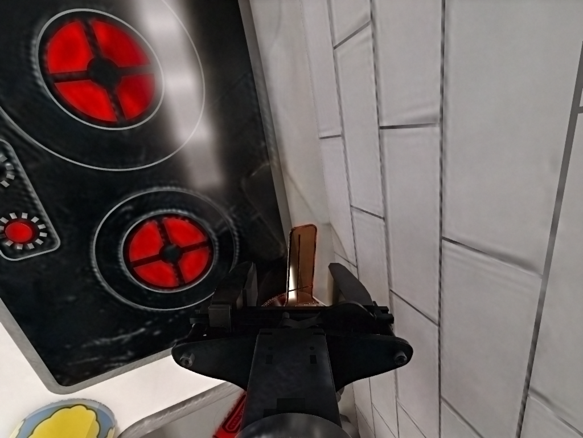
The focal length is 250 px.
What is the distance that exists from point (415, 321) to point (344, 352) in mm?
62

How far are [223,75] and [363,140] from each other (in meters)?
0.099

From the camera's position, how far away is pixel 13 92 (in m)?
0.130

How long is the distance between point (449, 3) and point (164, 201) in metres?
0.172

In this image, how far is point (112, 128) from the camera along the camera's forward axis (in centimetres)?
14.7

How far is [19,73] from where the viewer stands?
0.129 meters

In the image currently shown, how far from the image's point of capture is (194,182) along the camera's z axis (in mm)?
169

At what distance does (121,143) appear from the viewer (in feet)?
0.493

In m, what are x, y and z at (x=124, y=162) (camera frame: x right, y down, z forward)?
(-0.103, -0.035, 0.153)

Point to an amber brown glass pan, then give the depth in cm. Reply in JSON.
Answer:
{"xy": [299, 256], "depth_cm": 17.0}

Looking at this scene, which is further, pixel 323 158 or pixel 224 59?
pixel 323 158

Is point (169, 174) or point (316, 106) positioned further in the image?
point (316, 106)

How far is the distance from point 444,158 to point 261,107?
12.2 centimetres

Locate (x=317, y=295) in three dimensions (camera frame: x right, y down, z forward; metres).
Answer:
(0.024, 0.072, 0.233)

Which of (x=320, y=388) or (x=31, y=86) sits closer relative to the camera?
(x=320, y=388)

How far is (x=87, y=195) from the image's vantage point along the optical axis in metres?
0.151

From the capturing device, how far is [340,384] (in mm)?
109

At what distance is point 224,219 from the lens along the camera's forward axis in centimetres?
18.2
